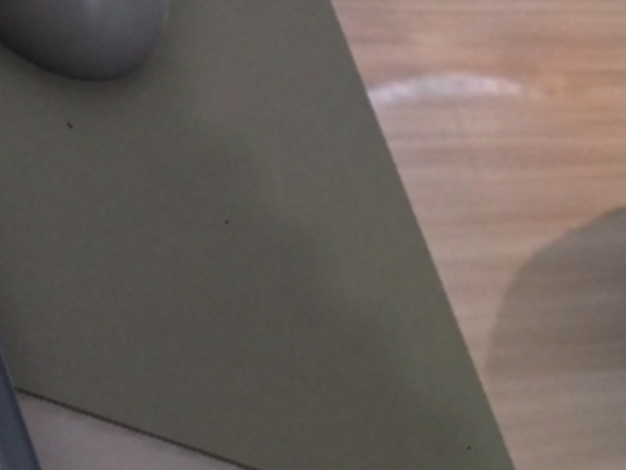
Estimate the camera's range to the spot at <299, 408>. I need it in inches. 13
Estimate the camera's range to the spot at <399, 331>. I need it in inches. 14
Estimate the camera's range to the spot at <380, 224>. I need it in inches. 14
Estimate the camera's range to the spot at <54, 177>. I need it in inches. 13
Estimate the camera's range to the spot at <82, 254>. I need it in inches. 13
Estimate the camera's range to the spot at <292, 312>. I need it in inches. 13
